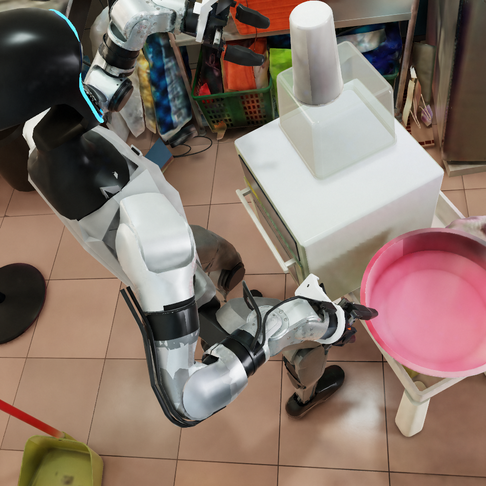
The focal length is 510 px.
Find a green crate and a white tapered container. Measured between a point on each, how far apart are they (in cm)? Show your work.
Green crate: at (218, 109), depth ≈ 192.2 cm
White tapered container: at (316, 79), depth ≈ 83.3 cm
Difference in the image plane ≈ 31.6 cm
Depth difference = 192.2 - 83.3 = 108.9 cm
Total distance = √(difference in the image plane² + depth difference²) = √(31.6² + 108.9²) = 113.4 cm
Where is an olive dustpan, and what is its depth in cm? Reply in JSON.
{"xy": [57, 458], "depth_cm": 158.6}
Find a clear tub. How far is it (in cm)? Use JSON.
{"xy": [359, 136], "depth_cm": 92.5}
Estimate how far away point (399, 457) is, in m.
1.385
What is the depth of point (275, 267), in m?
1.754
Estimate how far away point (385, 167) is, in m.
0.963
